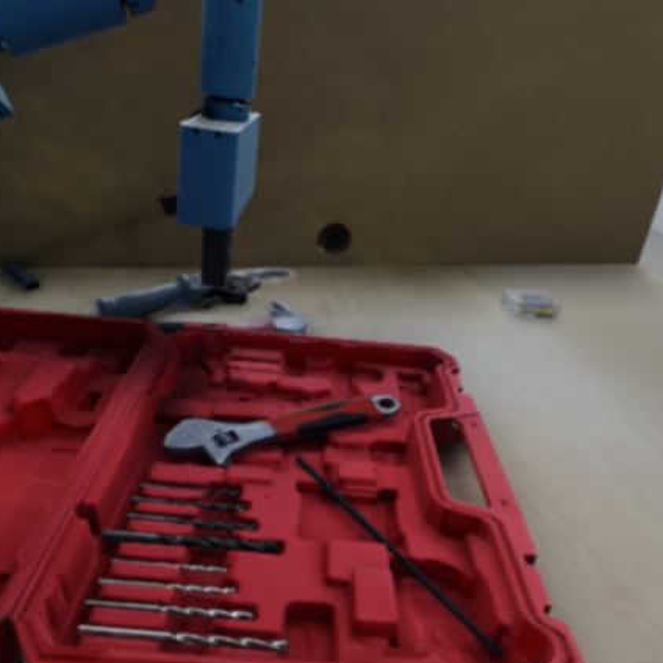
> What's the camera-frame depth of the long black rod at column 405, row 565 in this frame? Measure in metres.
About 0.351 m.
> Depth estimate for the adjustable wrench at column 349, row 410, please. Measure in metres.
About 0.447 m.
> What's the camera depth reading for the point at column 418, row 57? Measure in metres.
About 0.659 m.
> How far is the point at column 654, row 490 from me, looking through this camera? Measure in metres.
About 0.453 m.
